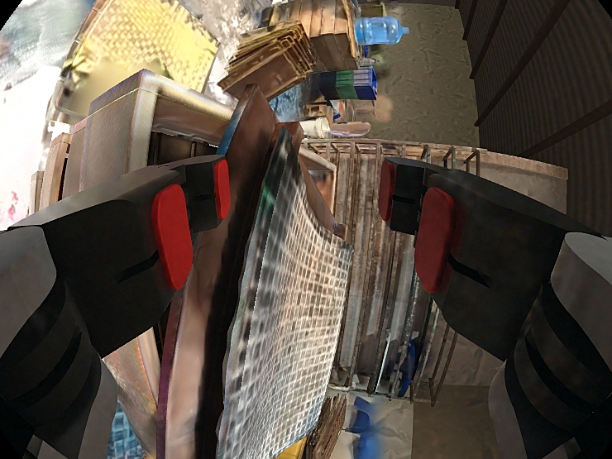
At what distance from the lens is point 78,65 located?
34.3cm

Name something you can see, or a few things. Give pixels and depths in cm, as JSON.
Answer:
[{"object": "grey gridded panel", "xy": [255, 403], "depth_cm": 23.4}]

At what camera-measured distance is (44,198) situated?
0.878ft

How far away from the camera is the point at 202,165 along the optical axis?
0.123 meters

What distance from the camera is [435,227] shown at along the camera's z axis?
7.6cm

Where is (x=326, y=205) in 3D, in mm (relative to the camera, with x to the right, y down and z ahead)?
(43, -51, 534)

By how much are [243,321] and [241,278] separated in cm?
3.3

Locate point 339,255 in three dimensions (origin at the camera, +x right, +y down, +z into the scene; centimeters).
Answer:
(7.7, 6.1, 57.5)

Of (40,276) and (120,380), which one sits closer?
(40,276)

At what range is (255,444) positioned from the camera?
26.3 cm

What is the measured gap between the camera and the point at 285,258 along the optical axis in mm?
294

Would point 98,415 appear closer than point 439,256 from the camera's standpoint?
Yes

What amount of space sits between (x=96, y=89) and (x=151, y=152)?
492 millimetres

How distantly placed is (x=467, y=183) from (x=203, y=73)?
1005 millimetres

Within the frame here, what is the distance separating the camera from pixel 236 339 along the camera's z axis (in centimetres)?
17.0

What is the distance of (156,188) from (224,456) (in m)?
0.222

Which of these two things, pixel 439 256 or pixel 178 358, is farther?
pixel 178 358

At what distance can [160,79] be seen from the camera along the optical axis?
143 mm
